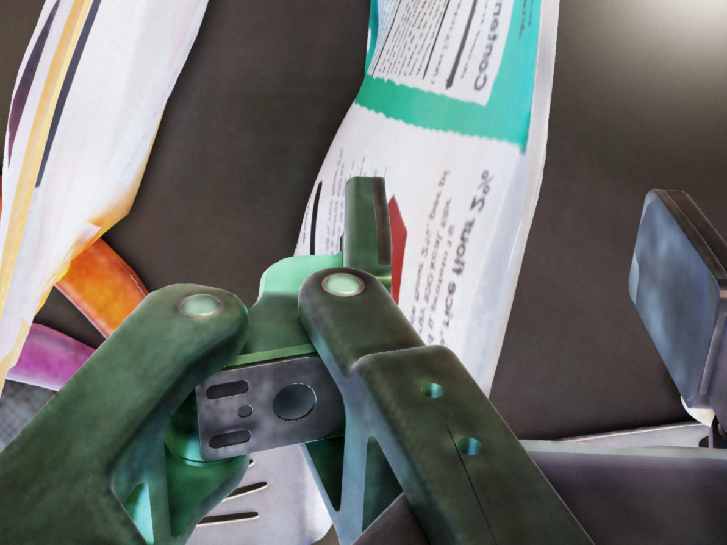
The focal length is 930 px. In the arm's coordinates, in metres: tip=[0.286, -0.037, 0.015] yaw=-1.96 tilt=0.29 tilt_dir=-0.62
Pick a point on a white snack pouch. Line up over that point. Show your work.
White snack pouch: at (86, 96)
Where the gripper would land: (439, 173)
Error right in the picture: about -0.080 m
Error up in the picture: about 0.019 m
Picture right, in the arm's axes = (cos(yaw), sin(yaw)) = (cos(-1.96), sin(-1.96)) = (-0.379, -0.925)
Picture up, in the arm's axes = (-sin(yaw), cos(yaw)) = (0.925, -0.379)
Move = error right * picture right + error up * picture up = -0.080 * (-0.379, -0.925) + 0.019 * (0.925, -0.379) = (0.048, 0.067) m
New position = tip + move = (0.286, -0.037) + (0.048, 0.067) = (0.334, 0.030) m
Length of the move = sqrt(0.048^2 + 0.067^2) = 0.082 m
Lined up already (within 0.02 m)? 0.082 >= 0.02, so no
